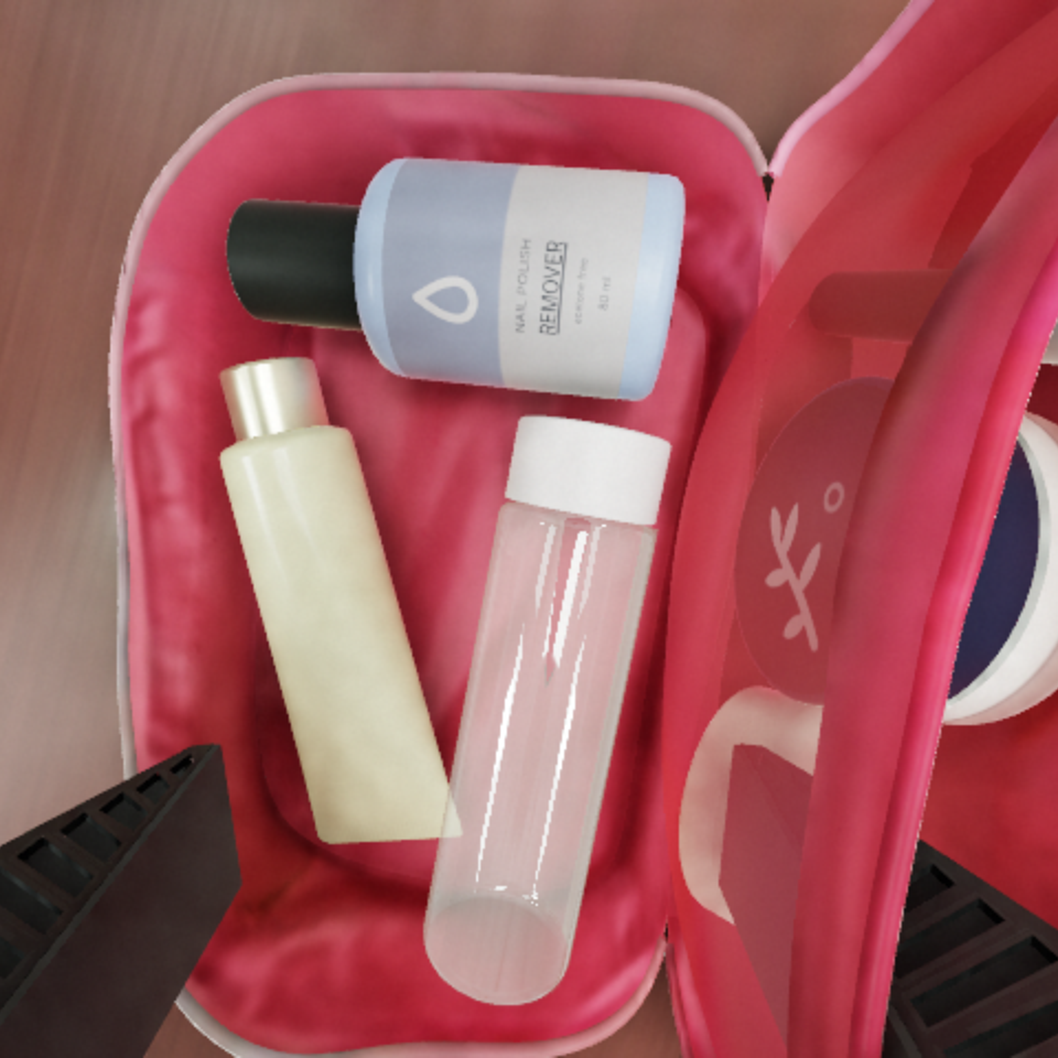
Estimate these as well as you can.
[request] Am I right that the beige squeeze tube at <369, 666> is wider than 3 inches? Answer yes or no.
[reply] no
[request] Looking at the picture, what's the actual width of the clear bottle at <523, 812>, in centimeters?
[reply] 3.5 centimeters or so.
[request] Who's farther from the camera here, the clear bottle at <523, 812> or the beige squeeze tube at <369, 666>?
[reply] I think the beige squeeze tube.
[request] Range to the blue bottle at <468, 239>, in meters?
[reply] Its depth is about 0.111 meters.
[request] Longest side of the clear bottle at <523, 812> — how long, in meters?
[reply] About 0.109 meters.
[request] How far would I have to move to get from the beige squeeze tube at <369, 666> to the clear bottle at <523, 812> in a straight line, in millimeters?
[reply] Just about 52 millimeters.
